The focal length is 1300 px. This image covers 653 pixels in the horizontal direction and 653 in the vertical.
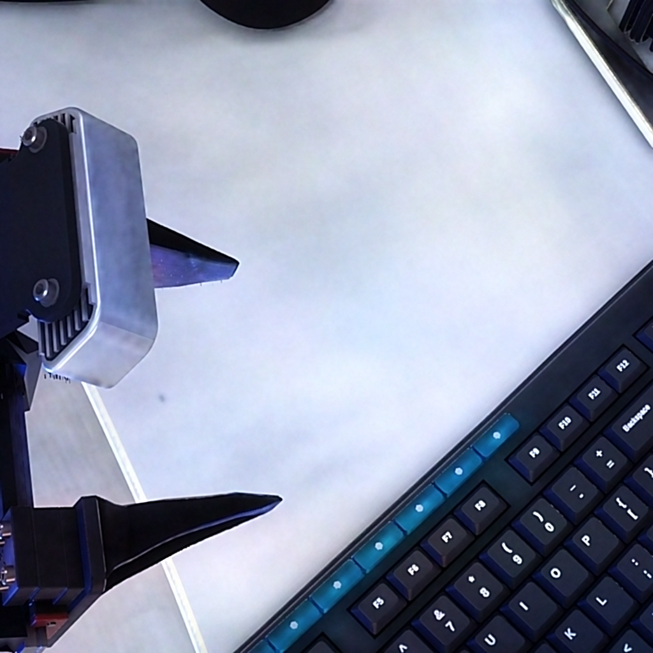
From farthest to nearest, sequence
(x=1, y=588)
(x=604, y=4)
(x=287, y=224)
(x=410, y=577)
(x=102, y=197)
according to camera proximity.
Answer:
(x=604, y=4)
(x=287, y=224)
(x=410, y=577)
(x=1, y=588)
(x=102, y=197)

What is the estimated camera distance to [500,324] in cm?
58.8

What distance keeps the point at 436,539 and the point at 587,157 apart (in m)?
0.225

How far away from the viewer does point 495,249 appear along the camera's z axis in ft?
1.991

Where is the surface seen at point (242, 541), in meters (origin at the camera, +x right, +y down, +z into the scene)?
(-0.034, 0.087, 0.530)

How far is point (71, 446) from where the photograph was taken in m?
0.607

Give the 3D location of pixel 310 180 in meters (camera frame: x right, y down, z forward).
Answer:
(-0.008, -0.069, 0.616)

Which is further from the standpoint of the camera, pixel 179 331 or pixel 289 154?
pixel 289 154

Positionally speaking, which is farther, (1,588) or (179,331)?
(179,331)

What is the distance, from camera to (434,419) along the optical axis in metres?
0.563

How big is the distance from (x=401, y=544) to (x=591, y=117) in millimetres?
255

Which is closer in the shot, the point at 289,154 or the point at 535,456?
the point at 535,456

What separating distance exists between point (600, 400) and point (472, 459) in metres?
0.061

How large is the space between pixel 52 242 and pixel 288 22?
13.98 inches

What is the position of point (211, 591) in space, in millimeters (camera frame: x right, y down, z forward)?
(-46, 106, 520)

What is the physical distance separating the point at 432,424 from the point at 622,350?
0.285 feet

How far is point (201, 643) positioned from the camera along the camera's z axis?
51.0 centimetres

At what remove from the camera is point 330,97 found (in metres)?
0.640

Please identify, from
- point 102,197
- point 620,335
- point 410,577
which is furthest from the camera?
point 620,335

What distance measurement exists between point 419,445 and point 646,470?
95 mm

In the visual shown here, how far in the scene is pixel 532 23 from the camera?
674mm

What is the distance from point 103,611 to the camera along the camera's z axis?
0.572m

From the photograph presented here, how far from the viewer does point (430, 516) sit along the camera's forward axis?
518 mm
